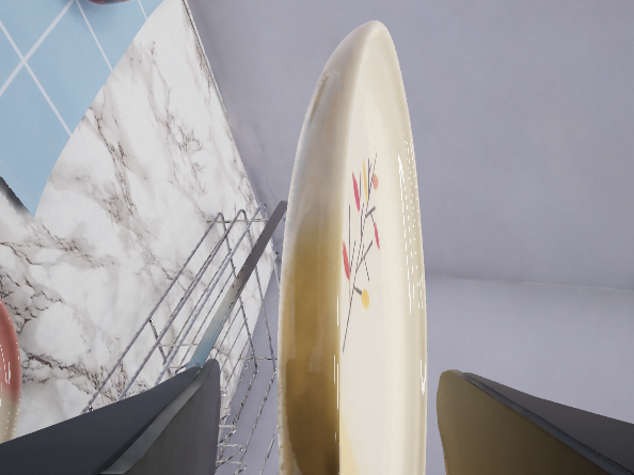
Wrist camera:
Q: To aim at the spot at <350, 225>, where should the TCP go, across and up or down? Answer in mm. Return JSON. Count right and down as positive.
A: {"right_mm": 8, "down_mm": -48}
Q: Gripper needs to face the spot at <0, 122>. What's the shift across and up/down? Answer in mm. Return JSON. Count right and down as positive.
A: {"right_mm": -208, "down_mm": -131}
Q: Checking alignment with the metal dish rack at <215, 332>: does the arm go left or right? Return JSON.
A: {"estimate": "left"}
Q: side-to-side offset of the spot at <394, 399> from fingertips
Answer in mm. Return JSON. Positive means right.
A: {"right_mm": 35}
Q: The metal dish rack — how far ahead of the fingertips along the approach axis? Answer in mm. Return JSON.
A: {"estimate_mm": 397}
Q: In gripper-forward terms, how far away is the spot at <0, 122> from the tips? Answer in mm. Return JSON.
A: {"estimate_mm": 284}
